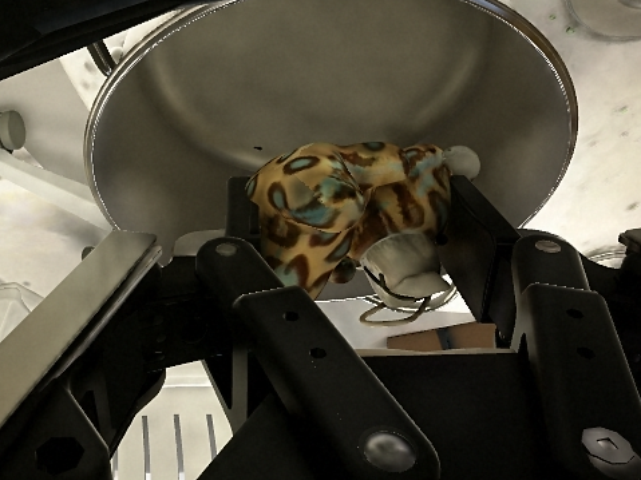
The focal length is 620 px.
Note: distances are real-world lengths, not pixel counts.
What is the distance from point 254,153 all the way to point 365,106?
0.155 feet

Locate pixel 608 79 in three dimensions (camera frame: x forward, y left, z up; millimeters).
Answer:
(232, -101, 58)

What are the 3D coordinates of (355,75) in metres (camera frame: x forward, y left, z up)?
(0.219, -0.012, 0.058)

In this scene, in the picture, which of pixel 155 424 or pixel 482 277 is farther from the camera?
pixel 155 424

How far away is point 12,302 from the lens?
68.2 cm

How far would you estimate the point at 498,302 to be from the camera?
0.457 ft

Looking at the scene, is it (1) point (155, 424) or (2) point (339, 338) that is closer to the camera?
(2) point (339, 338)

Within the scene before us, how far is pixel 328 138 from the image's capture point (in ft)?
0.80

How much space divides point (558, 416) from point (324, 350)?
1.17 inches

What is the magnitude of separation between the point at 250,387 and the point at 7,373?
3.8 cm

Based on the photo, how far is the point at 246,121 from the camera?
0.23 meters

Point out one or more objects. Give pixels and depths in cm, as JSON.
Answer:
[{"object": "leopard print plush toy", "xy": [337, 218], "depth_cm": 12.9}]

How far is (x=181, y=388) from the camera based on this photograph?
640 millimetres

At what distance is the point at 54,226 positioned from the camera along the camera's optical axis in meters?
1.19

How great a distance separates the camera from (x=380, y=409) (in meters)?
0.08

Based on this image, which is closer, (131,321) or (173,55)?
(131,321)

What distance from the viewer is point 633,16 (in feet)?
0.68
